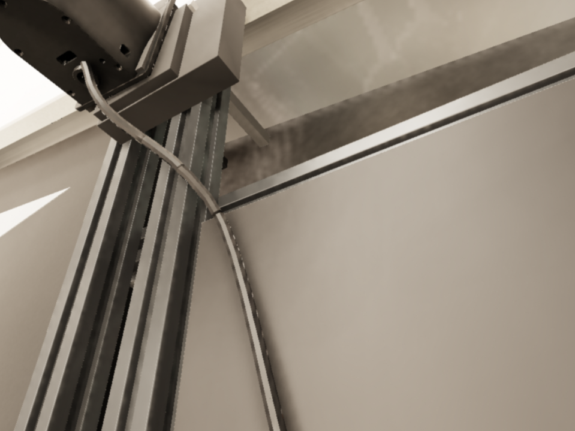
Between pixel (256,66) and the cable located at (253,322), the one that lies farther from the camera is pixel (256,66).
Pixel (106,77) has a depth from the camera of 0.31 m.
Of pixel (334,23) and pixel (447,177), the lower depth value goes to pixel (447,177).
